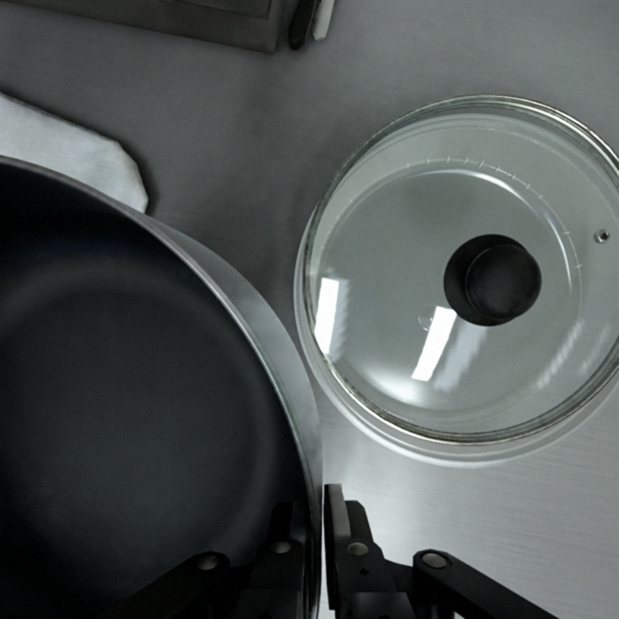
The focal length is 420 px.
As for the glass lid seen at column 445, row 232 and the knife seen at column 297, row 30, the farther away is the knife.
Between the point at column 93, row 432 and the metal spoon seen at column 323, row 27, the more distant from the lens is the metal spoon seen at column 323, row 27.
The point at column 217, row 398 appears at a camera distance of 228 mm.
